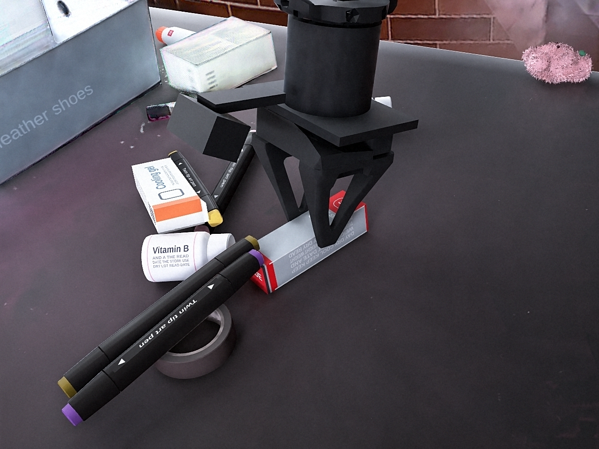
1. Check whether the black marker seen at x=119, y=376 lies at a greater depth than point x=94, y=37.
no
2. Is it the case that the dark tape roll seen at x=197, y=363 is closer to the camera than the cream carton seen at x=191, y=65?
yes
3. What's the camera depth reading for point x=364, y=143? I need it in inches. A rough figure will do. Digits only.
16
